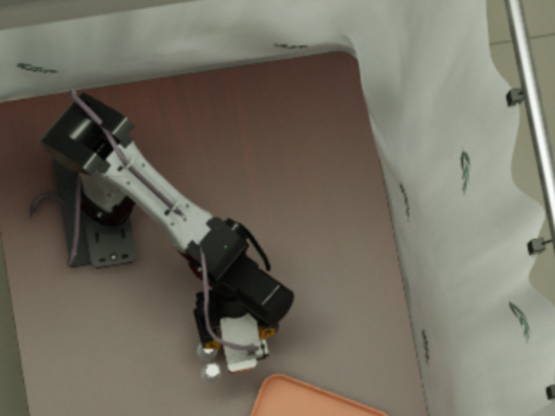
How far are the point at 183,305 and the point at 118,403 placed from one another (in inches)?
7.12

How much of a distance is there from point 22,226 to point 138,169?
46.2 centimetres

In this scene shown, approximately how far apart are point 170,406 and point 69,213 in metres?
0.333

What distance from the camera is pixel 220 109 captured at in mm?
3537

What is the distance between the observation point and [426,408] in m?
3.476

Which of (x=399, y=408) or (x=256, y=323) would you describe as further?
(x=399, y=408)

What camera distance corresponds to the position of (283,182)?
3523mm

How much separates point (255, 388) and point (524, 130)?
3.571ft

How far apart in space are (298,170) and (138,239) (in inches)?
10.65

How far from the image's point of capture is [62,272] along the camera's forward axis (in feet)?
11.395

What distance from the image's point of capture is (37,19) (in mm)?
1505

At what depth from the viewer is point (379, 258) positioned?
351.2 centimetres

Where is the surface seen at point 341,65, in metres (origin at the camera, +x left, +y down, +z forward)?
(-0.100, -0.224, 3.564)

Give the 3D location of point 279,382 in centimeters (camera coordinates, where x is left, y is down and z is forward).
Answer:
(-0.3, 26.6, 346.4)

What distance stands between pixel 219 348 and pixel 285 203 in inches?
11.35

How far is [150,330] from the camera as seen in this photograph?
3.467m

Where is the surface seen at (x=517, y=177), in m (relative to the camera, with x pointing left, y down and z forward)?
(-0.454, -0.057, 4.313)

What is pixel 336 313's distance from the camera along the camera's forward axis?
137.47 inches

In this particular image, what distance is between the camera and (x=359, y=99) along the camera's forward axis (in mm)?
3556

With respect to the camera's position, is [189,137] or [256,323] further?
[189,137]
